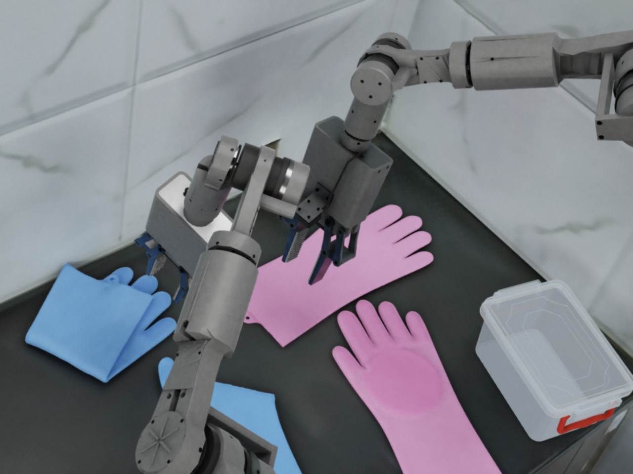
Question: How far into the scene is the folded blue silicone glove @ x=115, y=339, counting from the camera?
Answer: about 5.0 feet

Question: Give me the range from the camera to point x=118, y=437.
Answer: about 4.8 feet

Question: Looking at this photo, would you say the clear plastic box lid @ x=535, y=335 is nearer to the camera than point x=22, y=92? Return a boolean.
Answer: false

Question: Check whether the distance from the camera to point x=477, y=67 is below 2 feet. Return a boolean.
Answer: false

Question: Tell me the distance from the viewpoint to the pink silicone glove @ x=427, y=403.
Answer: about 5.2 feet

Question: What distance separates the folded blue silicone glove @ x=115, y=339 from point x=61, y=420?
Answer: about 0.4 feet

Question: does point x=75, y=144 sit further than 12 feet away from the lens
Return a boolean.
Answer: false

